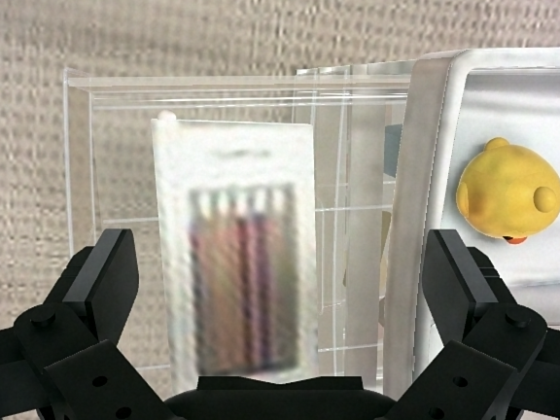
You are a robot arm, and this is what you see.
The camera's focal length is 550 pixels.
| distance from camera to the spot at pixel (556, 59) | 0.168 m. |
| the spot at pixel (541, 248) distance to camera | 0.218 m. |
| measured depth of the spot at pixel (389, 53) | 0.379 m. |
| range to the yellow toy at (520, 176) | 0.178 m. |
